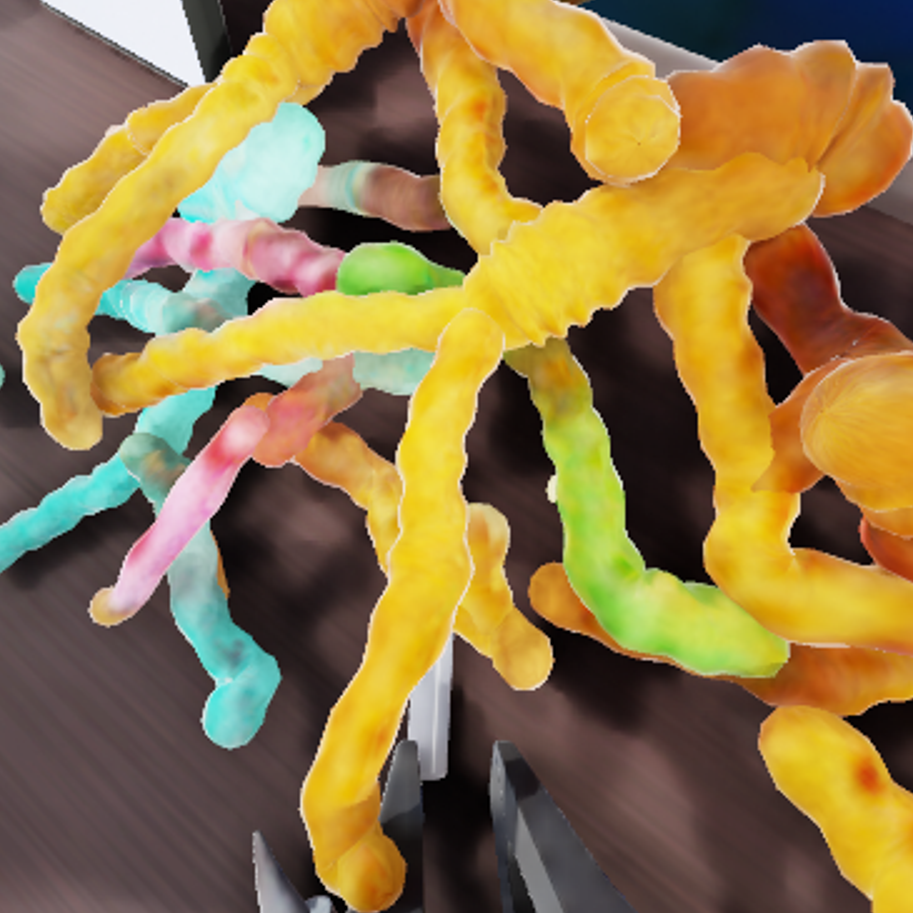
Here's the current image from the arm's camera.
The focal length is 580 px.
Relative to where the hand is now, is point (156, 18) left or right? left
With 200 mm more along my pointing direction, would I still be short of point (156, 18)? No.
